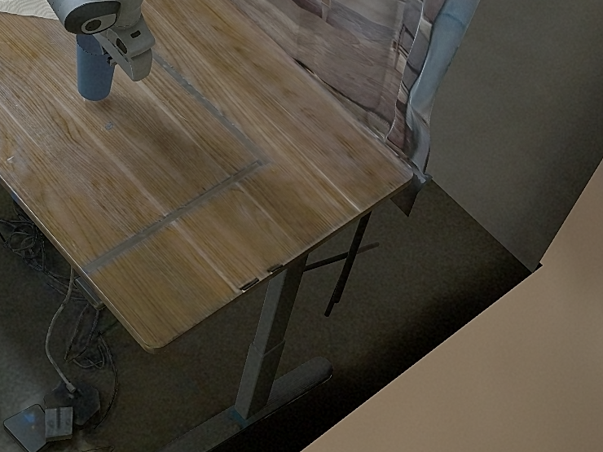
Input: Tell me if the power adapter at pixel [28, 439] is nearer to the camera than 4.1ft. Write 1 for yes and 0 for no.
Output: 0
Input: Tell me if the power brick at pixel [60, 426] is nearer to the camera than 18ft. Write 1 for yes and 0 for no.
Output: 1
Input: Tell me if pixel [53, 247] is nearer to the camera than 16ft. Write 1 for yes and 0 for no.
Output: 1
Input: Tell me if pixel [297, 236] is nearer to the camera than 3ft. Write 1 for yes and 0 for no.
Output: 0
Input: Tell me if pixel [260, 322] is nearer to the camera than 5ft. Write 1 for yes and 0 for no.
Output: 0
Input: Tell me if pixel [67, 328] is nearer to the camera than 20ft. Write 1 for yes and 0 for no.
Output: 1
